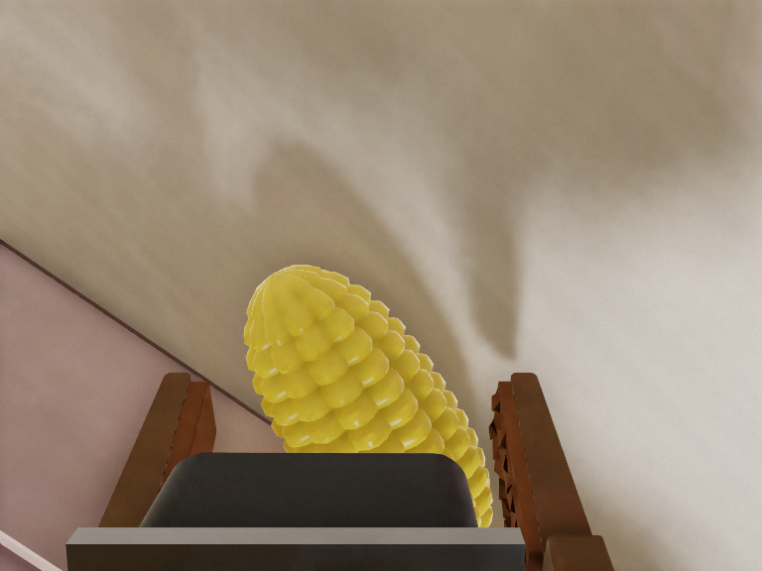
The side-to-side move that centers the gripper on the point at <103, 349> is 5 cm to the left.
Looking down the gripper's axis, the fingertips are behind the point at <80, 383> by 1 cm.
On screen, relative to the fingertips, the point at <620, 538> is lower.
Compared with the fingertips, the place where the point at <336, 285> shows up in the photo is higher.
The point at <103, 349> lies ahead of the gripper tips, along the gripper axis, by 2 cm.
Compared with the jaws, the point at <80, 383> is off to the left.
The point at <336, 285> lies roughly 2 cm from the fingertips.
